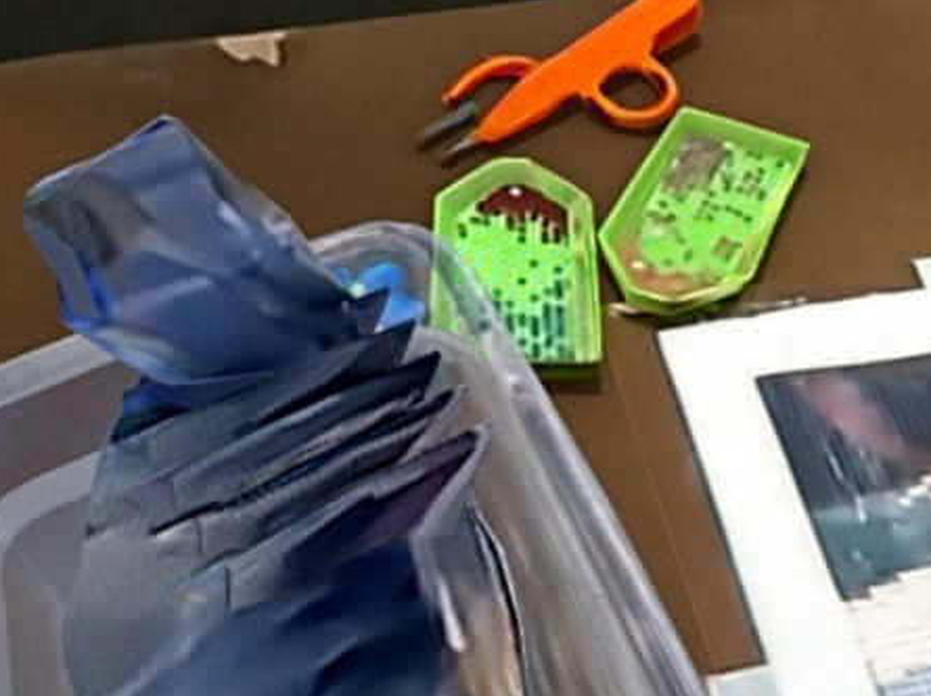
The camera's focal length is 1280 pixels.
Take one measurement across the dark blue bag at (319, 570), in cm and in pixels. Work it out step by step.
True size ≈ 7.2 cm
Edges: (73, 687), (464, 503)
Size in pixels = sqrt((464 - 73)^2 + (687 - 503)^2) = 432 px
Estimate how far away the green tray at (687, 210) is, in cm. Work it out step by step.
True size ≈ 4.9 cm
Edges: (631, 184), (765, 244)
Size in pixels = sqrt((765 - 631)^2 + (244 - 184)^2) = 147 px
Depth = focal length * true size / size in pixels = 1280 * 4.9 / 147 = 42.7 cm
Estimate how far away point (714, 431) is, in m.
0.36
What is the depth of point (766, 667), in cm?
31.0
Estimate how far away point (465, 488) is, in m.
0.23
